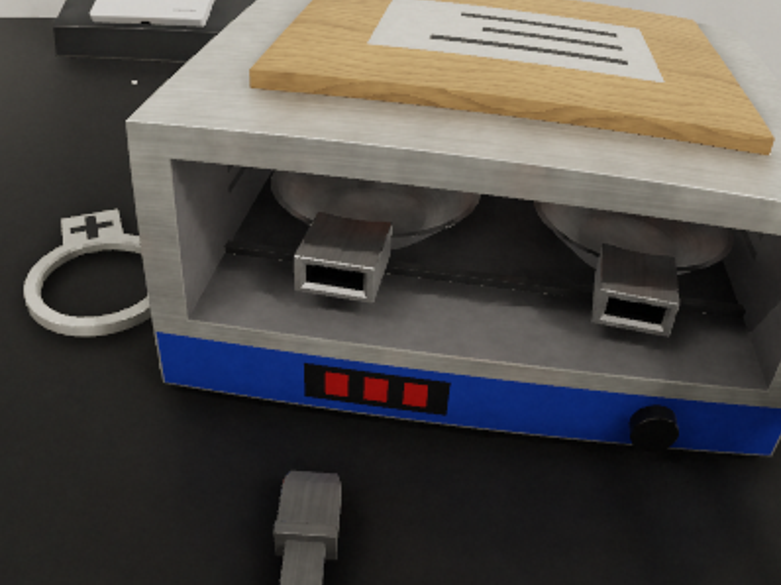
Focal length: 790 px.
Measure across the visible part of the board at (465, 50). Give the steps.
Actual size ≈ 14.7 cm
Edges: (288, 27), (741, 86)
Size in pixels = √((741 − 288)² + (86 − 27)²) = 457 px
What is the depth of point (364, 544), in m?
0.206
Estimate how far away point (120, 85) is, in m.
0.448
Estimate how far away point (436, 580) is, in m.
0.198
